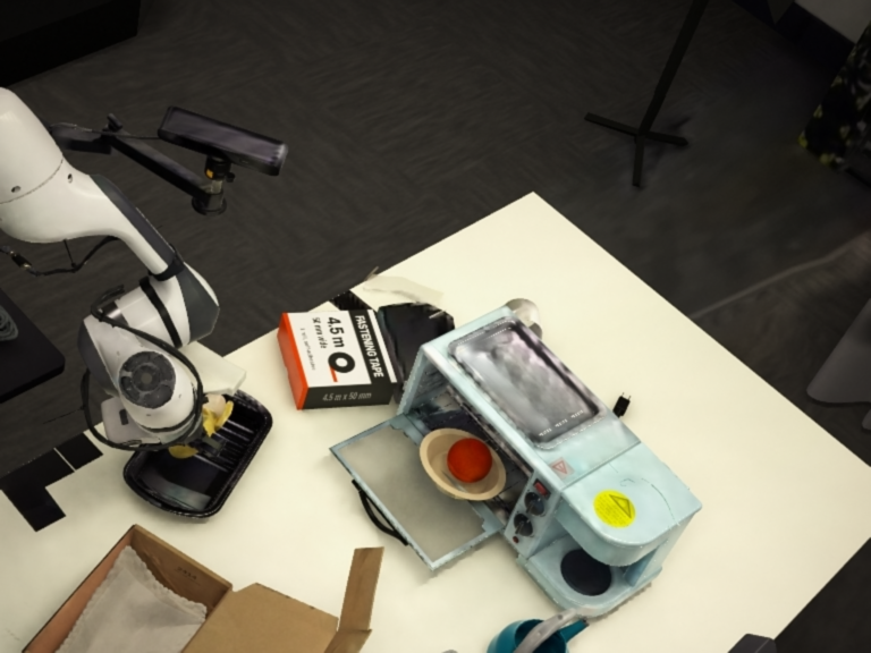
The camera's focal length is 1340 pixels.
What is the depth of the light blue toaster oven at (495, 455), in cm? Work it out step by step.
True size ≈ 47.6 cm
Edge pixels: (407, 384), (651, 580)
Size in the image = √((651 - 407)² + (580 - 384)²) = 313 px
Depth = focal length · true size / size in the image = 1340 · 47.6 / 313 = 203.8 cm
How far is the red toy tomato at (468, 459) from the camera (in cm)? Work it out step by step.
True size ≈ 6.8 cm
Edge pixels: (453, 444), (485, 476)
Size in the image = √((485 - 453)² + (476 - 444)²) = 45 px
Depth = focal length · true size / size in the image = 1340 · 6.8 / 45 = 202.5 cm
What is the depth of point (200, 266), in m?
3.377
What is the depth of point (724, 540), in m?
2.184
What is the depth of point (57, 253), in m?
3.283
